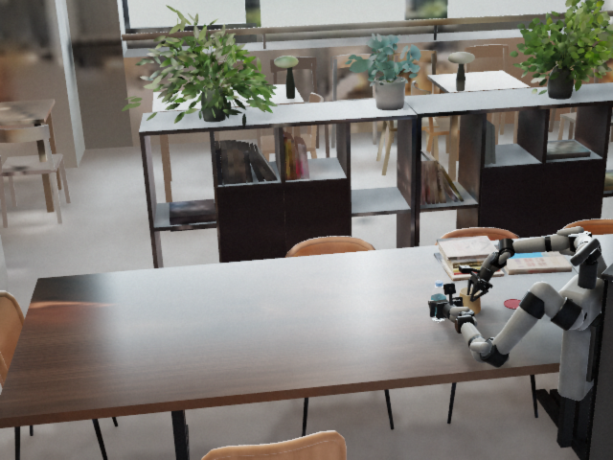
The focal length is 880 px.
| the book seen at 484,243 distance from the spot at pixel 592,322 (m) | 1.09 |
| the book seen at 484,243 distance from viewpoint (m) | 4.08 |
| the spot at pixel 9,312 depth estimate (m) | 3.96 |
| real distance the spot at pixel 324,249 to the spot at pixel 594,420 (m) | 1.63 |
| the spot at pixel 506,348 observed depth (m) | 2.96 |
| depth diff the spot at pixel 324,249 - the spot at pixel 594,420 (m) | 1.21 |
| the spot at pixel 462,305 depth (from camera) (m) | 3.46 |
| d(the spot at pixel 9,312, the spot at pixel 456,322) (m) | 2.01 |
